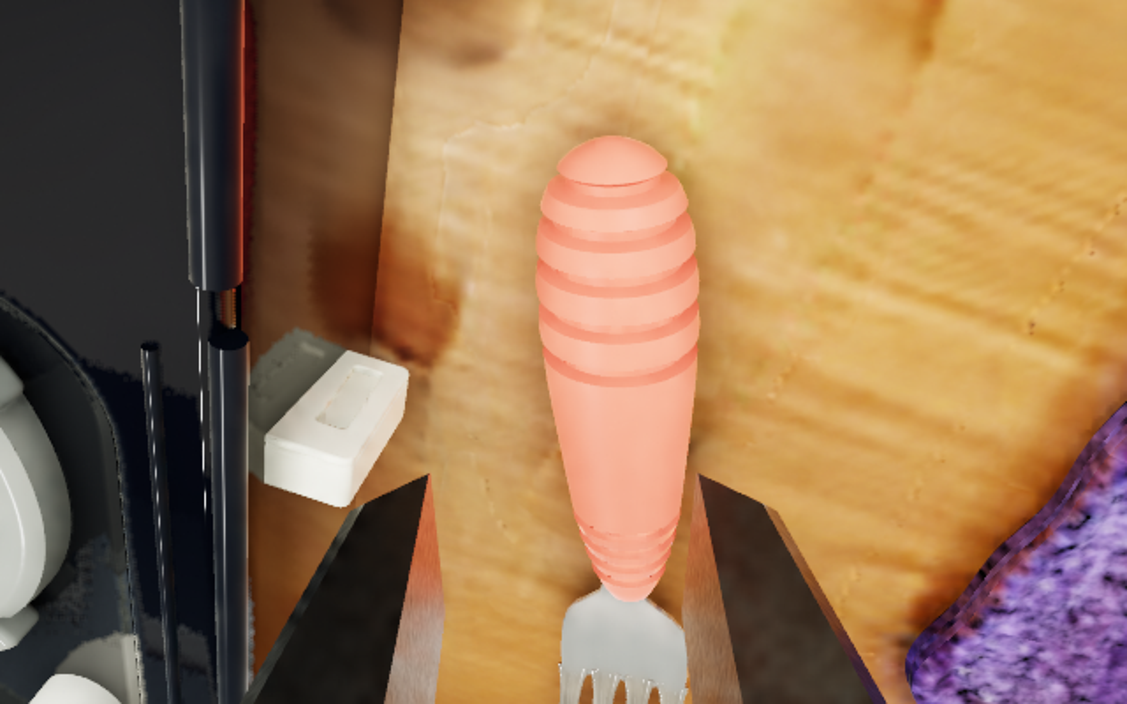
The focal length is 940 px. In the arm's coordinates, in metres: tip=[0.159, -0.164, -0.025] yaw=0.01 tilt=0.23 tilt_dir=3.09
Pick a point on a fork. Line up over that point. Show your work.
Fork: at (611, 374)
Going straight down, the gripper lands at: (605, 414)
Offset right in the image ~ 0.000 m
Offset up in the image ~ 0.007 m
Image right, in the arm's axes = (cos(yaw), sin(yaw)) = (cos(0.01), sin(0.01)) = (1.000, 0.010)
Image up, in the arm's axes = (-sin(yaw), cos(yaw)) = (-0.010, 1.000)
Move = offset right * image right + offset up * image up = 0.000 * (1.000, 0.010) + 0.007 * (-0.010, 1.000) = (0.000, 0.007) m
Goal = tip + move = (0.159, -0.164) + (0.000, 0.007) = (0.159, -0.157) m
Distance to move = sqrt(0.000**2 + 0.007**2) = 0.007 m
Already lined up (within 0.02 m)? 0.007 < 0.02, so yes
